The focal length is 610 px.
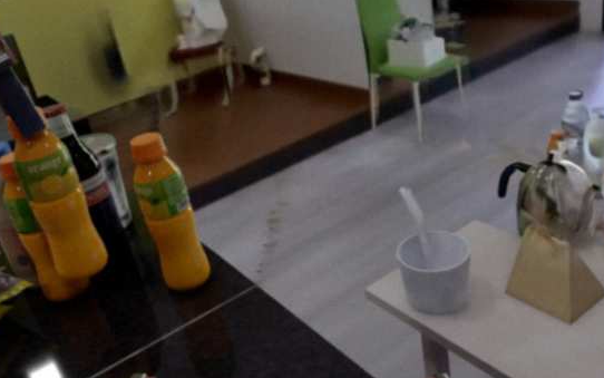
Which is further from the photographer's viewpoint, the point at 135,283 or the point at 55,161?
the point at 135,283

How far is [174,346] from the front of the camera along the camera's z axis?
552mm

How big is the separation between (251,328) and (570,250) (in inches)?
30.53

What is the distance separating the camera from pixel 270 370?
50.3 cm

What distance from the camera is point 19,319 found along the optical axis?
63.5cm

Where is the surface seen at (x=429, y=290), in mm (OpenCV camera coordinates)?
(238, 189, 1141)

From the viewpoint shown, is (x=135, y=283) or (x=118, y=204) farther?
(x=118, y=204)

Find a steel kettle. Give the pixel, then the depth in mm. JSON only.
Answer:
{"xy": [549, 203], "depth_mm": 1243}

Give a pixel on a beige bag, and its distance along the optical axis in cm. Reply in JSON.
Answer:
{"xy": [567, 289], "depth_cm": 110.3}

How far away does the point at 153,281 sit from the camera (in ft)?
2.148

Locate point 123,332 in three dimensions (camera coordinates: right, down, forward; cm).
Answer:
(-17.2, 13.8, 58.4)

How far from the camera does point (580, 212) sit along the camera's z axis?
1.199m

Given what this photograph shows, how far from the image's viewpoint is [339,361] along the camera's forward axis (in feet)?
1.635

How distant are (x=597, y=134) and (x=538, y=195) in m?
0.243

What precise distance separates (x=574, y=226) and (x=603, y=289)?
0.478 ft

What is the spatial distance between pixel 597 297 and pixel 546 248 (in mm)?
127

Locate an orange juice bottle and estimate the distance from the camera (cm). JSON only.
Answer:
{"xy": [47, 176], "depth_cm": 52.4}

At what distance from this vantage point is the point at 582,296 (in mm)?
1113

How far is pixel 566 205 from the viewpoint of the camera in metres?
1.235

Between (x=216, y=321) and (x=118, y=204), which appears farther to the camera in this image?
(x=118, y=204)
